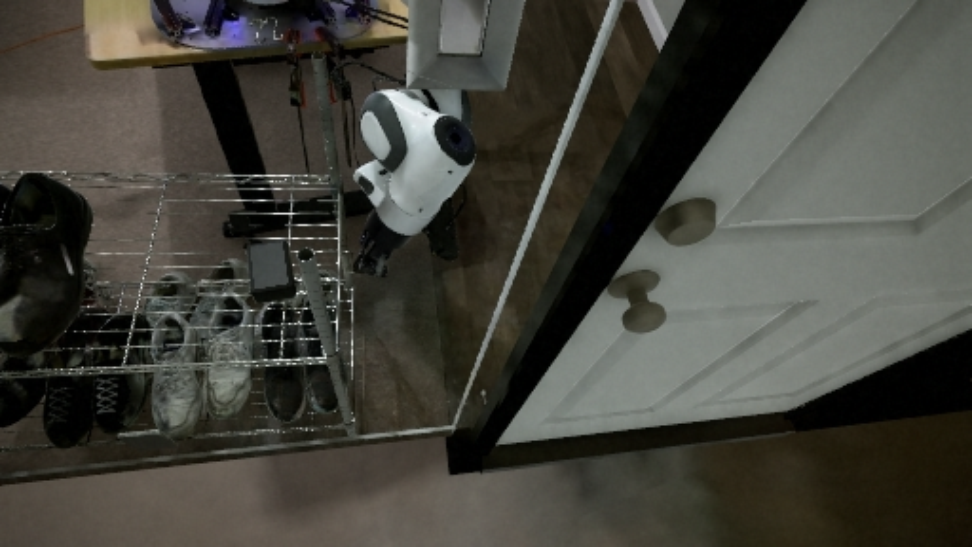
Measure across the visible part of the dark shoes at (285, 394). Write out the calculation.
Actual span ≈ 9.2 cm
Edge pixels: (264, 394), (305, 394)
Span in pixels = 305 - 264 = 41 px
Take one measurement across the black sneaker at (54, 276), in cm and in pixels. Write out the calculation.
Actual span ≈ 28.2 cm
Edge pixels: (54, 178), (54, 341)
Span in pixels = 341 - 178 = 163 px
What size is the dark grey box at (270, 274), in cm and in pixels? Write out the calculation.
Actual span ≈ 10.7 cm
Edge pixels: (266, 243), (275, 301)
Span in pixels = √((275 - 266)² + (301 - 243)²) = 59 px
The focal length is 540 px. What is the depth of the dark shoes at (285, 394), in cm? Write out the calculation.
Distance from the camera = focal length × actual span / span in pixels = 540 × 9.2 / 41 = 121.2 cm
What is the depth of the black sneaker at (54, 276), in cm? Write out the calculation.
Distance from the camera = focal length × actual span / span in pixels = 540 × 28.2 / 163 = 93.4 cm
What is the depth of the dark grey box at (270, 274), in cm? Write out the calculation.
Distance from the camera = focal length × actual span / span in pixels = 540 × 10.7 / 59 = 97.9 cm
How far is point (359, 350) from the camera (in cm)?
154.6
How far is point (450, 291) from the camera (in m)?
1.695
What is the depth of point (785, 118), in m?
0.441
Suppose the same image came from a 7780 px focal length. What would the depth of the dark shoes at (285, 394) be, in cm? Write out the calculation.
Distance from the camera = focal length × actual span / span in pixels = 7780 × 9.2 / 41 = 1745.8 cm
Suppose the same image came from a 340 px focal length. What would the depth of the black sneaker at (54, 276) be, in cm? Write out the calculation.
Distance from the camera = focal length × actual span / span in pixels = 340 × 28.2 / 163 = 58.8 cm
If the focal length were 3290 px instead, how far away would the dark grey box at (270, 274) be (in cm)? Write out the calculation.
Distance from the camera = focal length × actual span / span in pixels = 3290 × 10.7 / 59 = 596.7 cm
